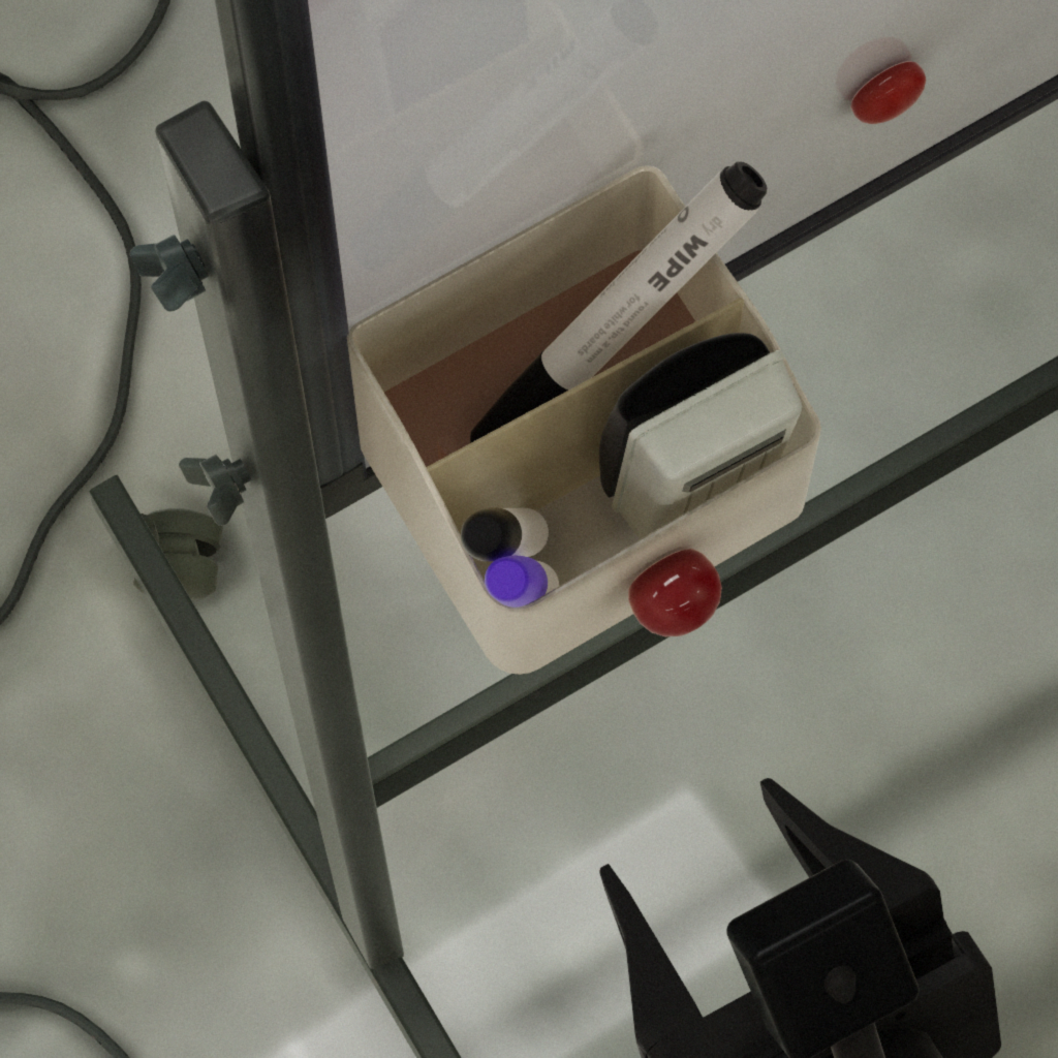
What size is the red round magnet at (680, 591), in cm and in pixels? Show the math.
Actual size ≈ 3.0 cm
Edge pixels: (638, 620), (715, 569)
Size in the image = √((715 - 638)² + (620 - 569)²) = 92 px
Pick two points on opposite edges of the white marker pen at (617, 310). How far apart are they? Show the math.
Actual size ≈ 1.7 cm
Edge pixels: (600, 294), (638, 331)
Size in the image = √((638 - 600)² + (331 - 294)²) = 53 px
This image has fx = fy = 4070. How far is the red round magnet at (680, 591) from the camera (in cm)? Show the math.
Distance from the camera = focal length × actual size / size in the image = 4070 × 3.0 / 92 = 132.7 cm
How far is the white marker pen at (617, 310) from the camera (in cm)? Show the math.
Distance from the camera = focal length × actual size / size in the image = 4070 × 1.7 / 53 = 130.5 cm
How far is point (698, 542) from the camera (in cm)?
133.7
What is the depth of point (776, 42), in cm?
128.2
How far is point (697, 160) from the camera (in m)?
1.34
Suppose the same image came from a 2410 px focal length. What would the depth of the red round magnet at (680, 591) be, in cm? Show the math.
Distance from the camera = focal length × actual size / size in the image = 2410 × 3.0 / 92 = 78.6 cm
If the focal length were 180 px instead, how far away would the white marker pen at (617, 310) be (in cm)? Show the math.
Distance from the camera = focal length × actual size / size in the image = 180 × 1.7 / 53 = 5.8 cm
